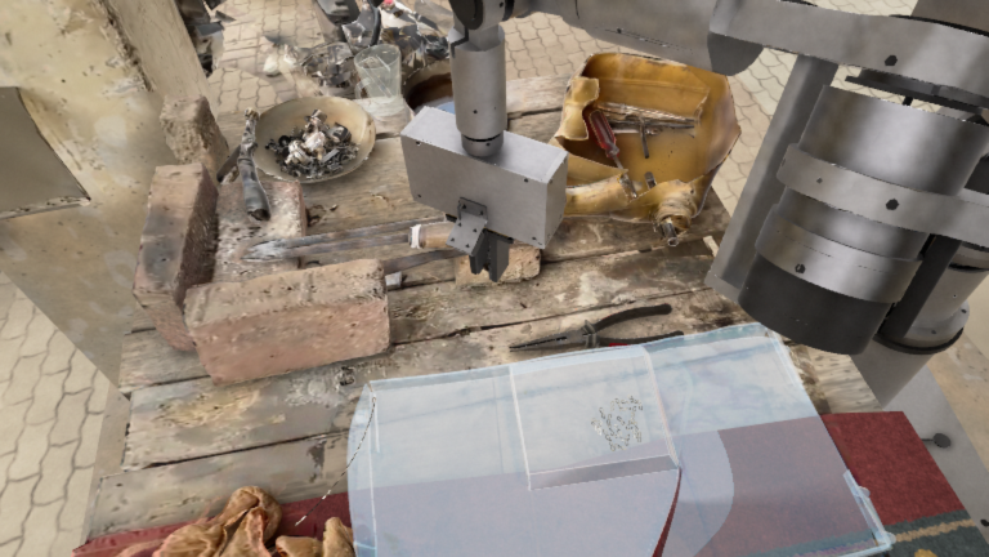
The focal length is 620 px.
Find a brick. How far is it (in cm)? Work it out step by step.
Location: (298, 301)
Opposite edges: (190, 339), (388, 306)
Apparent span = sqrt((388 - 190)^2 + (339 - 306)^2) = 201 px
Real span: about 21.0 cm
Depth = focal length * real span / apparent span = 620 * 21.0 / 201 = 64.8 cm
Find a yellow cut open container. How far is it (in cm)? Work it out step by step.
Location: (674, 85)
Opposite edges: (560, 125), (723, 161)
Apparent span = sqrt((723 - 560)^2 + (161 - 125)^2) = 167 px
Real span: about 23.1 cm
Depth = focal length * real span / apparent span = 620 * 23.1 / 167 = 85.8 cm
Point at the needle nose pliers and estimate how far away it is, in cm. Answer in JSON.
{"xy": [556, 341], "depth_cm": 72.4}
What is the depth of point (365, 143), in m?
0.963
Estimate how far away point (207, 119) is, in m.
0.898
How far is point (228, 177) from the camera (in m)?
0.899
